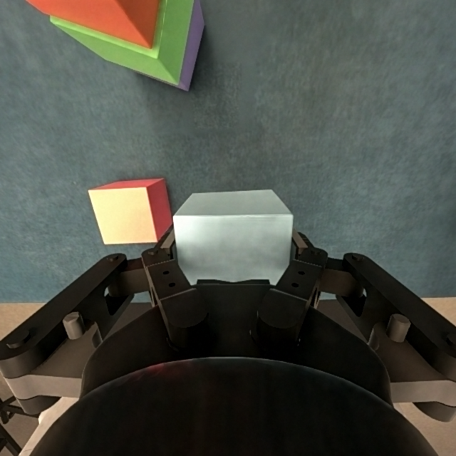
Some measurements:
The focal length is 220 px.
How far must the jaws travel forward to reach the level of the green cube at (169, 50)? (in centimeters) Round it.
6 centimeters
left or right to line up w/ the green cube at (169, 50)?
Left
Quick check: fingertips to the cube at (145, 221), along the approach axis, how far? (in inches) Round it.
4 inches
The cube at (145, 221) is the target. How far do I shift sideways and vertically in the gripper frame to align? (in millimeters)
Left: 107 millimeters; down: 26 millimeters
